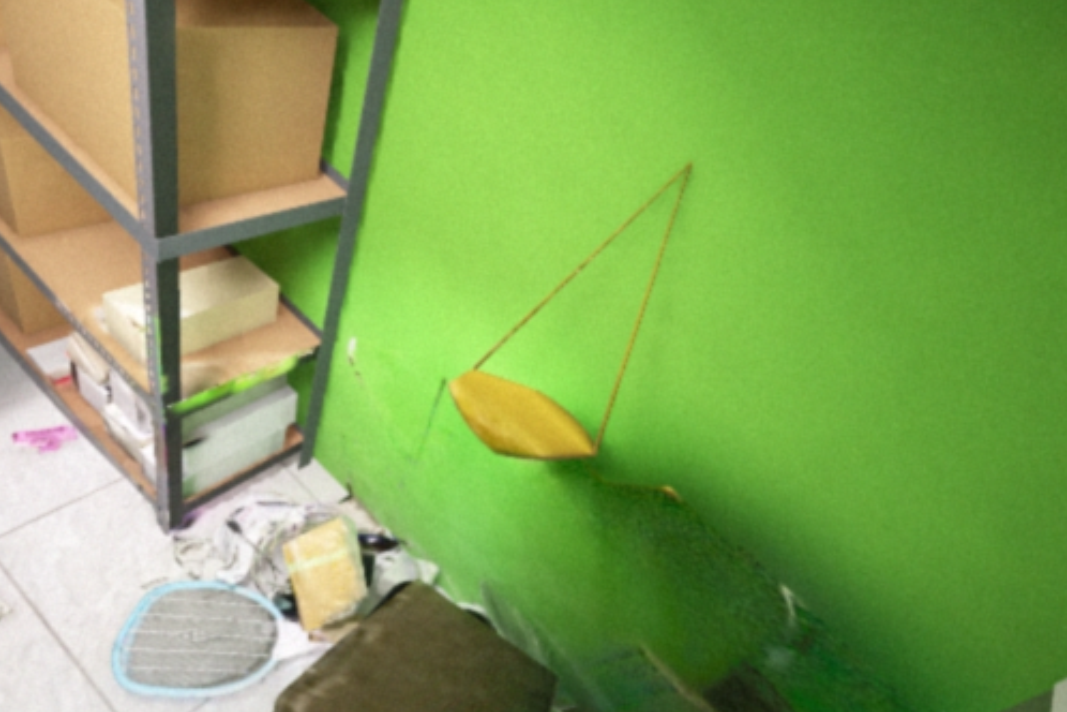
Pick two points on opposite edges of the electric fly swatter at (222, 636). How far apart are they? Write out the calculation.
Real size ≈ 20.5 cm
Edges: (222, 583), (222, 694)
Size in pixels = 694 - 583 = 111 px
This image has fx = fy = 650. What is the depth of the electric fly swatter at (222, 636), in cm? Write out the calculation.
Distance = focal length * real size / size in pixels = 650 * 20.5 / 111 = 120.0 cm
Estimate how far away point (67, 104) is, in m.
0.896
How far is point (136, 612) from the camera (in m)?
1.209
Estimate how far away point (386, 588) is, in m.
1.405
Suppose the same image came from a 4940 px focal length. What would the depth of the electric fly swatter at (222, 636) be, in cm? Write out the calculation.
Distance = focal length * real size / size in pixels = 4940 * 20.5 / 111 = 912.3 cm
